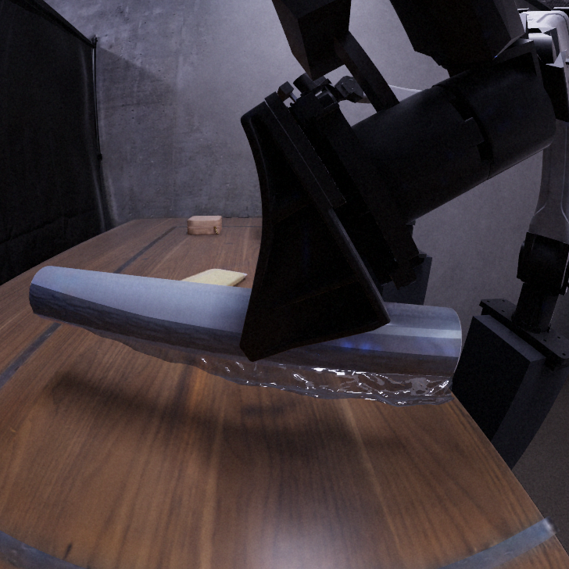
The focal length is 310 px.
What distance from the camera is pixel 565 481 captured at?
2.497ft

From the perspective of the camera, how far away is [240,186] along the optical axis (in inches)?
48.20

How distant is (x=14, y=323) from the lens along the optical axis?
1.062ft

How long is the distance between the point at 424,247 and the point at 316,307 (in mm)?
1400

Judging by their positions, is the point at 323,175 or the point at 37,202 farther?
the point at 37,202

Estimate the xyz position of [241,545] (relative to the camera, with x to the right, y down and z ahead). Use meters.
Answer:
(-0.024, 0.146, 0.128)

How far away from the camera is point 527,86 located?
90 millimetres

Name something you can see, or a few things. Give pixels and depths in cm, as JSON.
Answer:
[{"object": "pink jewelry box", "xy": [198, 223], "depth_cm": 88.9}, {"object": "long silver cylinder", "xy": [177, 316], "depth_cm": 17.0}]

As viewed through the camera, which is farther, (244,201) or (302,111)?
(244,201)

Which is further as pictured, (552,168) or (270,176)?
(552,168)

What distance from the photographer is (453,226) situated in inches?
52.63

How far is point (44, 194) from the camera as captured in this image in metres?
0.712

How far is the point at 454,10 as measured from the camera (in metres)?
0.071

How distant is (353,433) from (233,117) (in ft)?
4.055

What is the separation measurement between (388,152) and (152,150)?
1.296 m

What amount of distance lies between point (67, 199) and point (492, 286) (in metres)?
2.040

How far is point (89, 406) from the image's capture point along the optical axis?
21.8 cm

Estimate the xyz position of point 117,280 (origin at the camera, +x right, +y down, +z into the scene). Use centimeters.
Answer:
(-11.2, -0.2, 18.6)
